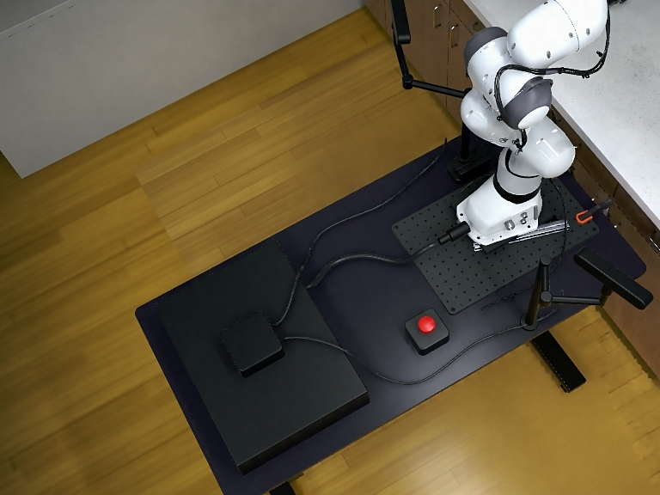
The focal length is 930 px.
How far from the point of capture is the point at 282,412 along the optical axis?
2.19 meters

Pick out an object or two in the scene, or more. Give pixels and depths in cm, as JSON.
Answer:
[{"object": "brown panel", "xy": [381, 4], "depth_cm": 364.0}]

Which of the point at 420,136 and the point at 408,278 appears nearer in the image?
the point at 408,278

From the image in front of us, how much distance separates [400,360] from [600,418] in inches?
42.06

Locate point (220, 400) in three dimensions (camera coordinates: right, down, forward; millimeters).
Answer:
(-262, 367, 2224)

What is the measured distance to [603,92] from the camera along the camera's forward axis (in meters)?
2.61

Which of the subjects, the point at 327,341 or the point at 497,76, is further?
the point at 327,341

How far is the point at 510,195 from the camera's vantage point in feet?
7.50

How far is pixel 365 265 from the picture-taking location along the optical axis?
8.038 ft

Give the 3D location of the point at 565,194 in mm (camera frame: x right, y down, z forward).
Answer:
(627, -141, 2471)

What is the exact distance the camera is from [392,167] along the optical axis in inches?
140.49

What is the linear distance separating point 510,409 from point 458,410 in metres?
0.17

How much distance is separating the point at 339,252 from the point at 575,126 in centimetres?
75.5

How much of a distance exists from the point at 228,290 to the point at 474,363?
64.4 centimetres

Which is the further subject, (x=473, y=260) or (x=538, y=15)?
(x=473, y=260)

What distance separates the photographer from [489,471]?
3018 mm

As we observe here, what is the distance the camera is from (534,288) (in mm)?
2125

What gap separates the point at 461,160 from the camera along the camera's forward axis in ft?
8.18
